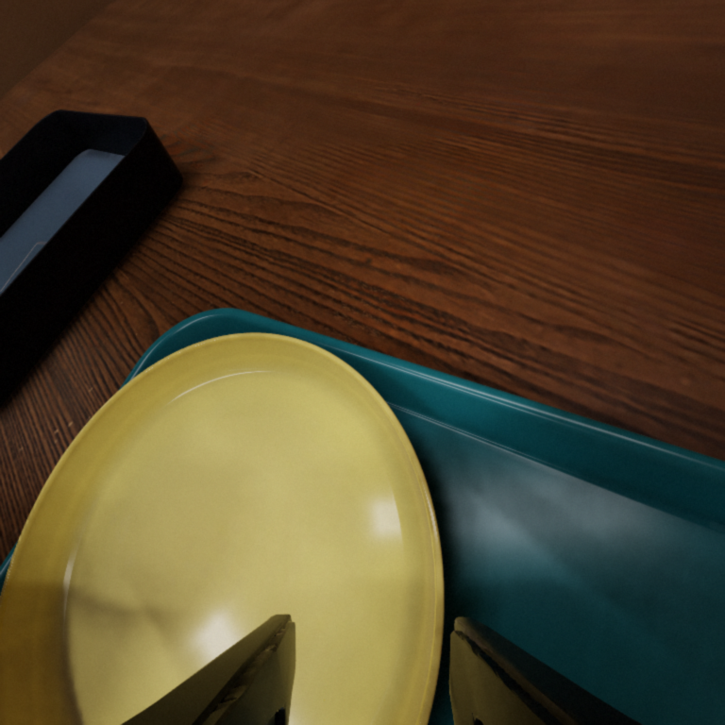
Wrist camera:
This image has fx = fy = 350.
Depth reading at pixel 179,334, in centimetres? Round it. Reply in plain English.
The depth is 19 cm.
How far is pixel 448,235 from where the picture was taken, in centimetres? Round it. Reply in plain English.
About 18 cm.
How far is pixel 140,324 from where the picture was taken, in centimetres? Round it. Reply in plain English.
The camera is 23 cm from pixel 140,324.
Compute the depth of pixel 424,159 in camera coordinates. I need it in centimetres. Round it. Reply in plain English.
Roughly 21 cm.
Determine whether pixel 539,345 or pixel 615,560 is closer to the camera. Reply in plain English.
The closer one is pixel 615,560.
